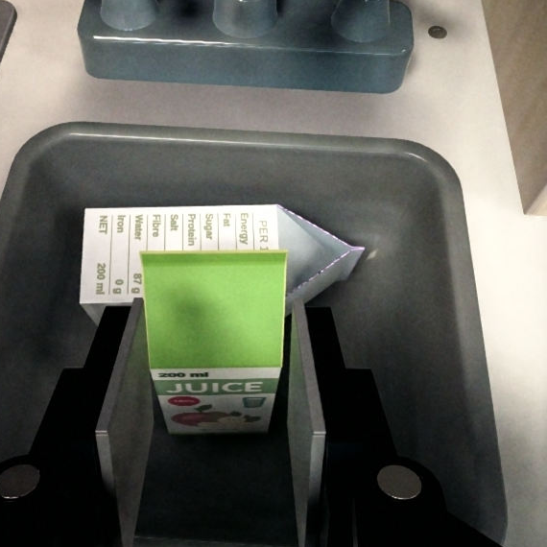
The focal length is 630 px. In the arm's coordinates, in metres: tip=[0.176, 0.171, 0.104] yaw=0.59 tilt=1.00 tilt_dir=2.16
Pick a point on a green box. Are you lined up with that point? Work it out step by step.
Green box: pixel (216, 335)
Where the gripper would land if lowered vertically: (225, 470)
Error right in the image: about -0.002 m
Error up in the image: about 0.018 m
Image right, in the arm's axes = (cos(yaw), sin(yaw)) = (cos(0.59), sin(0.59)) = (0.831, 0.556)
Image up, in the arm's axes = (-sin(yaw), cos(yaw)) = (-0.556, 0.831)
Move = error right * image right + error up * image up = -0.002 * (0.831, 0.556) + 0.018 * (-0.556, 0.831) = (-0.012, 0.014) m
Target = tip + move = (0.176, 0.171) + (-0.012, 0.014) = (0.164, 0.185) m
Length of the move = sqrt((-0.012)^2 + 0.014^2) = 0.018 m
Lined up (within 0.02 m)? 0.018 < 0.02, so yes
